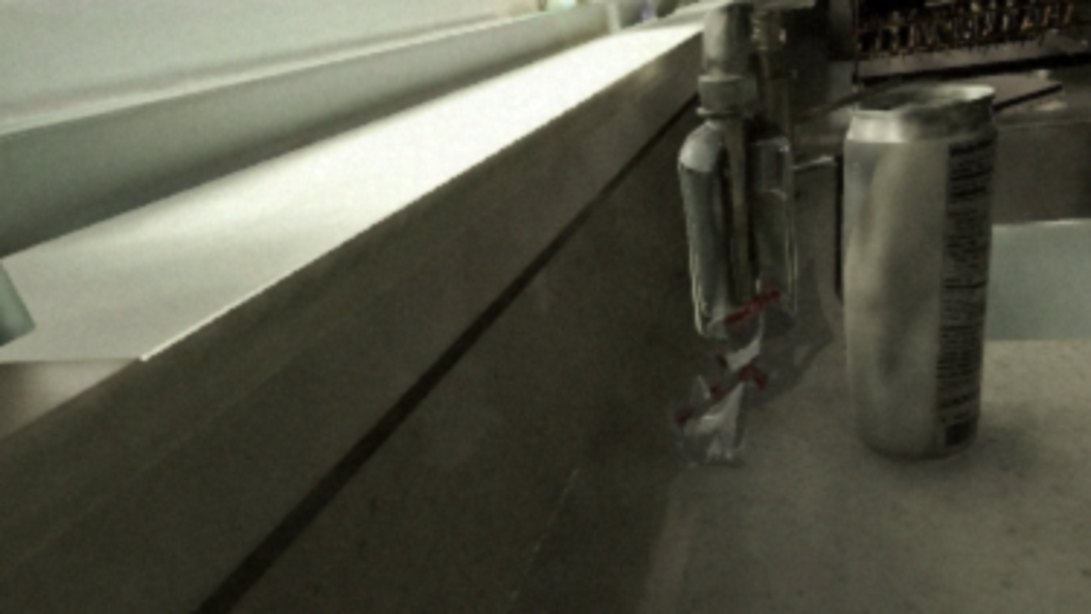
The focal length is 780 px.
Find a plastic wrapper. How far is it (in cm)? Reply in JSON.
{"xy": [766, 365], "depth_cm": 41.0}
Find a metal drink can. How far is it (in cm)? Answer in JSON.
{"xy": [909, 190], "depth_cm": 29.9}
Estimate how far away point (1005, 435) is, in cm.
37.2
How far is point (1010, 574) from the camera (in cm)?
29.1
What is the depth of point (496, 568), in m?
0.304
